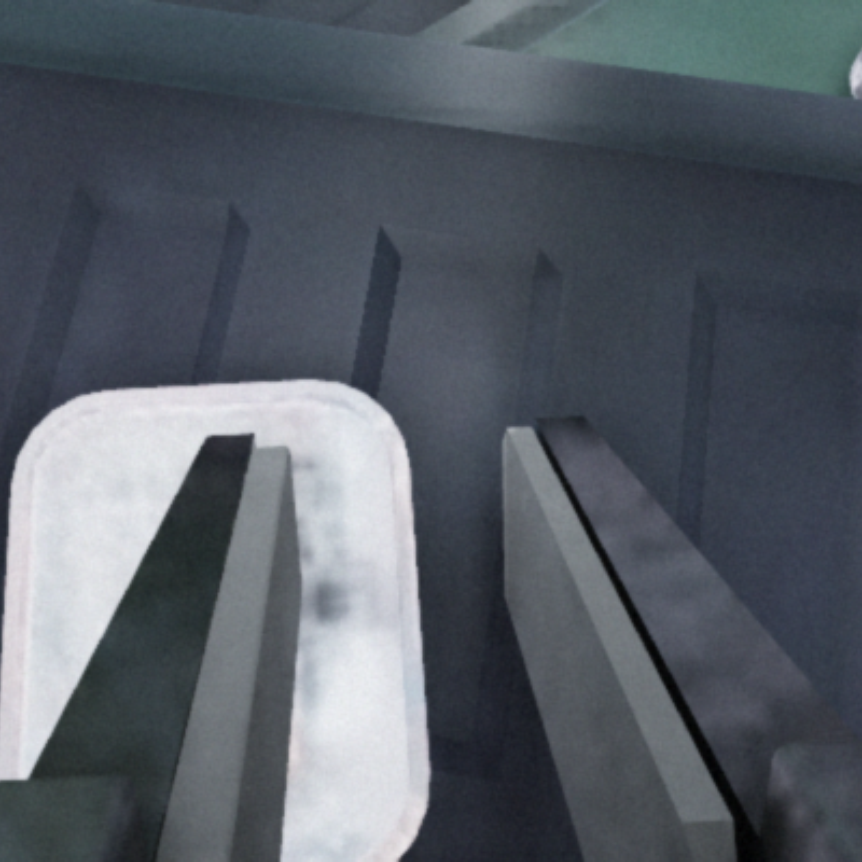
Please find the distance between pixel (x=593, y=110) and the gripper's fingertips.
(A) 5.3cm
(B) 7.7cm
A
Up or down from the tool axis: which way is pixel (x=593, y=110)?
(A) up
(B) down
A
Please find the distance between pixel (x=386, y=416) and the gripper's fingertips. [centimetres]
0.9cm
